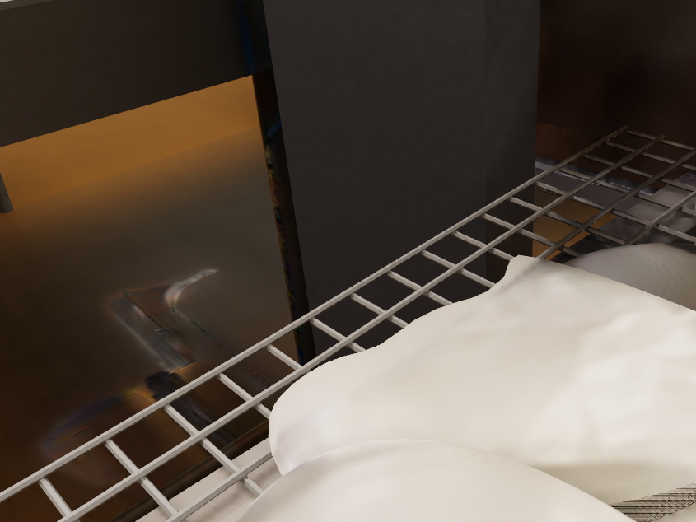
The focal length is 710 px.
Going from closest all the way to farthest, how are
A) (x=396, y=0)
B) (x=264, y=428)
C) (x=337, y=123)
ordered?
(x=396, y=0)
(x=337, y=123)
(x=264, y=428)

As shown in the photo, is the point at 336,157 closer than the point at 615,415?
No

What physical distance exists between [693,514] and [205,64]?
0.515 meters

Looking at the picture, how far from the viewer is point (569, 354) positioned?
21.7cm

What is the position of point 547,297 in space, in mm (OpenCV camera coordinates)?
(69, 13, 245)

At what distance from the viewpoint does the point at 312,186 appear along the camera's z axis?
0.489 metres

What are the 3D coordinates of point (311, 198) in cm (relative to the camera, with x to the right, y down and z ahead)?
(-2.5, -4.4, 49.4)

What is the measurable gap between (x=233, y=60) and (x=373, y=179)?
0.226 meters

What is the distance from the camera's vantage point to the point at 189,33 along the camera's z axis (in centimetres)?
58.1

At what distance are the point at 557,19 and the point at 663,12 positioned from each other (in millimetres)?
96

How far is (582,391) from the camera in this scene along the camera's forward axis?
0.663 feet

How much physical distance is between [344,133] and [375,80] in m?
0.043

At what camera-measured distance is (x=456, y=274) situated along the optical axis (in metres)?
0.473

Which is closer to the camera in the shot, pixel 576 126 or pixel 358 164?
pixel 358 164

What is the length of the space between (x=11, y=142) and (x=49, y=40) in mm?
80

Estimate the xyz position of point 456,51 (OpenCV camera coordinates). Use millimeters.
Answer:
(61, -118, 398)

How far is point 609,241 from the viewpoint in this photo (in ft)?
1.199

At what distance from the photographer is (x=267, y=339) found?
11.85 inches

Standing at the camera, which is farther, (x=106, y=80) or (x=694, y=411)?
(x=106, y=80)

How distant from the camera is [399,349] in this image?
0.227m

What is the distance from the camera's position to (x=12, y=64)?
0.505 m

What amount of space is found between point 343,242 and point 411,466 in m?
0.336

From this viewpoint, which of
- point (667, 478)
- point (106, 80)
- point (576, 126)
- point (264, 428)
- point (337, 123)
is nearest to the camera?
point (667, 478)
